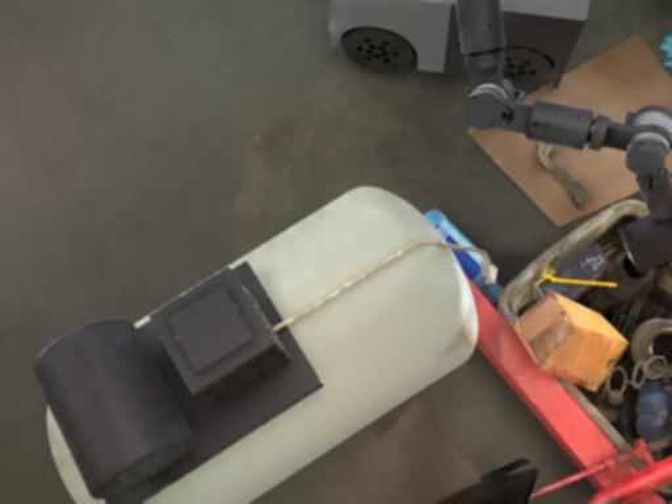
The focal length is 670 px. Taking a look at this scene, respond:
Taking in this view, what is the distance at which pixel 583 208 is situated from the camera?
1.619m

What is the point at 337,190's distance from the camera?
1690 mm

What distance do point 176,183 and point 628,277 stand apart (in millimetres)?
1097

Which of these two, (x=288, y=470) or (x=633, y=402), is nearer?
(x=288, y=470)

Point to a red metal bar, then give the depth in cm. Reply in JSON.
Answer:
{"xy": [613, 495], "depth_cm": 121.2}

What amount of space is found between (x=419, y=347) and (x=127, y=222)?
92.2 centimetres

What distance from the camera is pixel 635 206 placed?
1.452 metres

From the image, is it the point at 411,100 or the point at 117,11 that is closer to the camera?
the point at 411,100

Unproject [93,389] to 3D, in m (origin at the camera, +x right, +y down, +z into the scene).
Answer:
(-0.327, 0.185, 0.911)

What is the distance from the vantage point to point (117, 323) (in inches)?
38.48

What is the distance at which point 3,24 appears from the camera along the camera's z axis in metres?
1.936

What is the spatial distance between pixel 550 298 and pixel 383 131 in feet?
2.068

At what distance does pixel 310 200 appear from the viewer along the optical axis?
168.9 cm

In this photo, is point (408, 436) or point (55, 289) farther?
point (55, 289)

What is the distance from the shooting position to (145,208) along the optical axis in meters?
1.722

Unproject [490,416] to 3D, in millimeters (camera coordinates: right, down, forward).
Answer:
(342, 365, 1495)

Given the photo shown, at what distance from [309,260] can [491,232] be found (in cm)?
65.0

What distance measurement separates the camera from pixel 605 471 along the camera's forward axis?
1.286 metres

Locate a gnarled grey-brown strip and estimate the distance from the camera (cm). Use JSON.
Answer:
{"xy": [568, 176], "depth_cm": 160.1}
